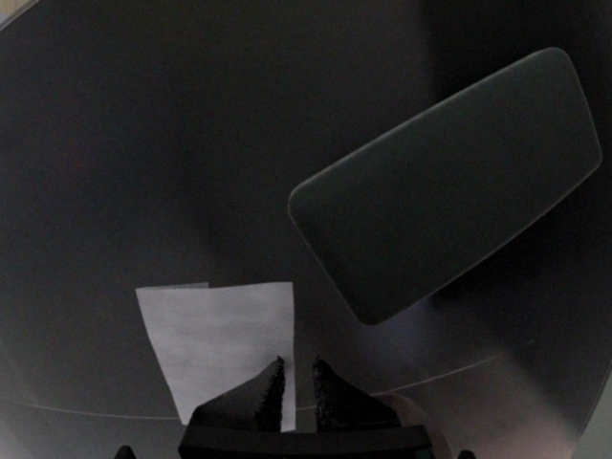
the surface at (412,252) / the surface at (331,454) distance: 3 inches
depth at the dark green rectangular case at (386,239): 4 inches
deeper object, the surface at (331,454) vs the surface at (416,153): the surface at (416,153)
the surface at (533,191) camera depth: 4 inches
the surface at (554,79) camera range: 4 inches
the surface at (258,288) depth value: 6 inches
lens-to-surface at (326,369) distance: 5 inches
